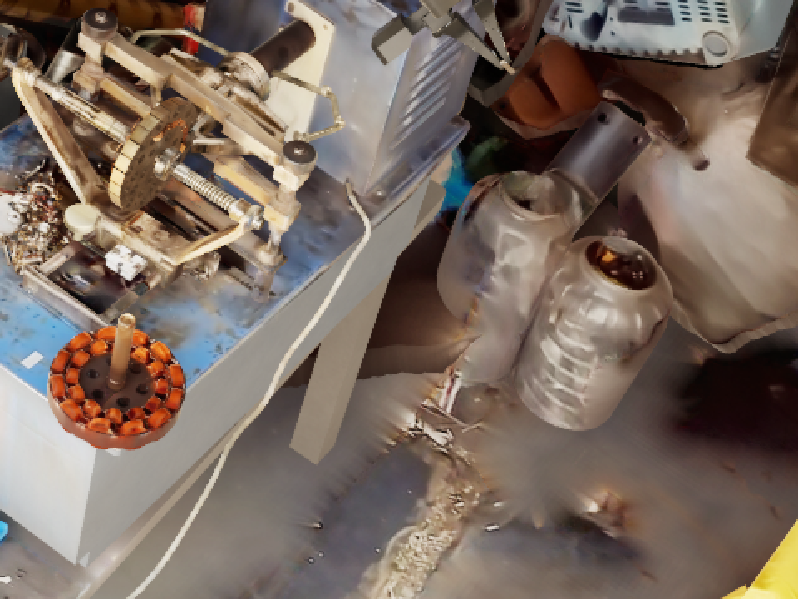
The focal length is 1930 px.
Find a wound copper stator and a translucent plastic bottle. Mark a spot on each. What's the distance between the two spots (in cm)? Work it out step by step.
Wound copper stator: pixel (110, 378), depth: about 184.6 cm
Translucent plastic bottle: pixel (604, 313), depth: about 290.1 cm
Offset across the image: about 55.7 cm
Depth offset = 290.1 - 184.6 = 105.5 cm
Total distance = sqrt(offset across the image^2 + depth offset^2) = sqrt(55.7^2 + 105.5^2) = 119.3 cm
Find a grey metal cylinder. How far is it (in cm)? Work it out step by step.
Pixel: (589, 180)
Edges: (559, 151), (608, 191)
Size in the image = sqrt((608 - 559)^2 + (191 - 151)^2) = 63 px
Actual size: about 9.6 cm
Depth = focal length * actual size / size in the image = 1930 * 9.6 / 63 = 294.1 cm
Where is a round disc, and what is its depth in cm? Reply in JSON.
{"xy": [148, 158], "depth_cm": 187.6}
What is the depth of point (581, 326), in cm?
292.8
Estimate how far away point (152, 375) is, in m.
1.867
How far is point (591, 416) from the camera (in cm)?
308.5
